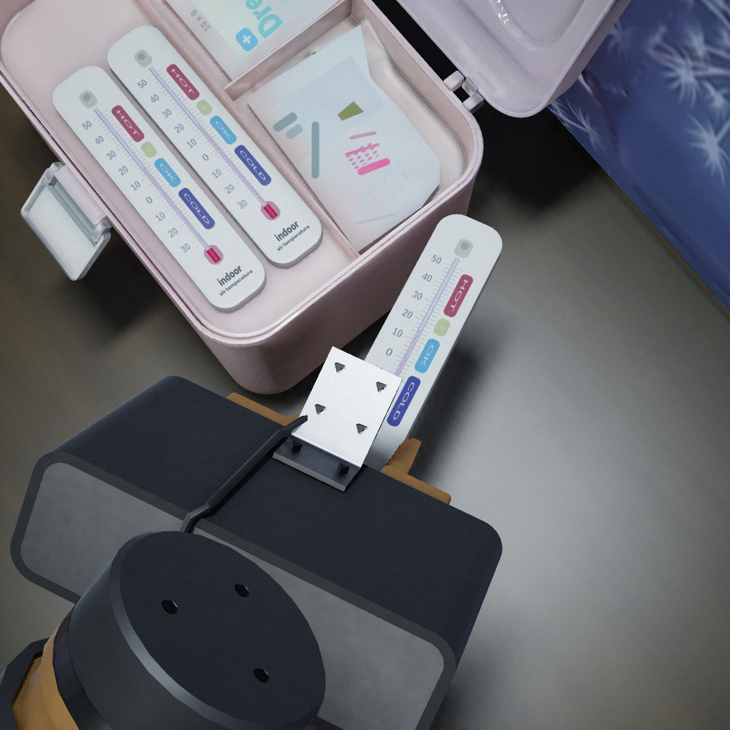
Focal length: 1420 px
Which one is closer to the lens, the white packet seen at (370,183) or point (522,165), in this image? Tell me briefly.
It's the white packet seen at (370,183).
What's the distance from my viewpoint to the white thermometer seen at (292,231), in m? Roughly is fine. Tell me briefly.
Somewhere near 0.67 m.
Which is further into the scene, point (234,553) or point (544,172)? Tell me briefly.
I'd go with point (544,172).
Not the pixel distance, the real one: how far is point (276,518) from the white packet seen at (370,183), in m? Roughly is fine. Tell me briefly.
I'd say 0.26 m.
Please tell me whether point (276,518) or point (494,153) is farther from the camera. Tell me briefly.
Point (494,153) is more distant.
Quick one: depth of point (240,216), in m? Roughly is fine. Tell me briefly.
That's 0.67 m.
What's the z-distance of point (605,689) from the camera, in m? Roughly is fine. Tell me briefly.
It's about 0.73 m away.
